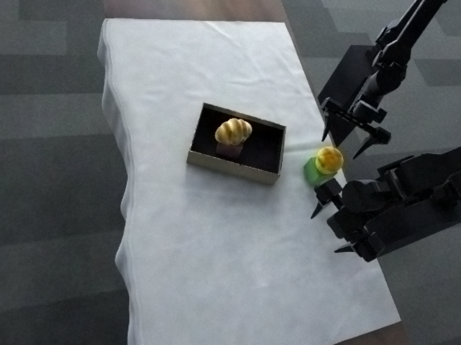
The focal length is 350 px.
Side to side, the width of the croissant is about 7.9cm.
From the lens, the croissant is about 86.8cm away.
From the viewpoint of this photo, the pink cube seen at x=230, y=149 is 92.3cm away.
